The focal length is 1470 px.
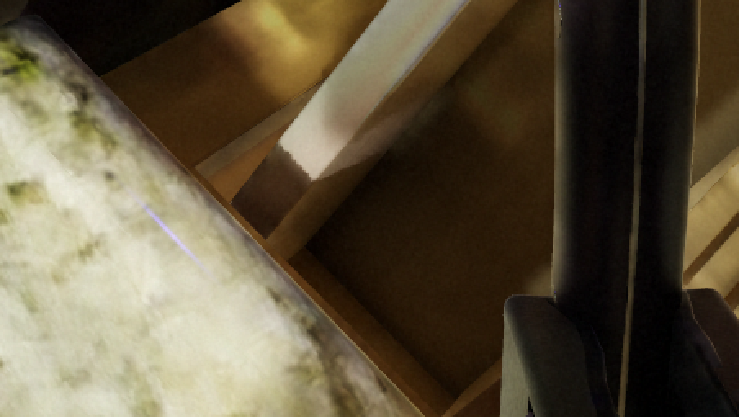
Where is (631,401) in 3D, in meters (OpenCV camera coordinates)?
(0.029, 0.021, 0.162)

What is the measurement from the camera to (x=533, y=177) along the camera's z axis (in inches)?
16.32

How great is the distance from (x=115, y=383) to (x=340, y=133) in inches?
3.33

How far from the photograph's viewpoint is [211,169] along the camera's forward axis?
378mm

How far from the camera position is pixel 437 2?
0.316 metres

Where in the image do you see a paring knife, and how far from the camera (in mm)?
(644, 25), 142 mm

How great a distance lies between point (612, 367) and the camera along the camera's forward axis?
16.0 centimetres

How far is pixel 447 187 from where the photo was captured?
431 millimetres

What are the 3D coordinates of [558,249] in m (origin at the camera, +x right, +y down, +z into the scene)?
(0.020, 0.004, 0.160)

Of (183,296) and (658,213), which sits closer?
(658,213)

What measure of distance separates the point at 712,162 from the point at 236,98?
0.411ft

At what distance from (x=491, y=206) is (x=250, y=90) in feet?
0.277

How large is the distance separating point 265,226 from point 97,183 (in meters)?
0.093

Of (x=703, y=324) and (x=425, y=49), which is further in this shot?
(x=425, y=49)

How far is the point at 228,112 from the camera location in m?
0.374

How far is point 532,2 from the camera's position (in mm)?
391

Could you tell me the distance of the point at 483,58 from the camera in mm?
406
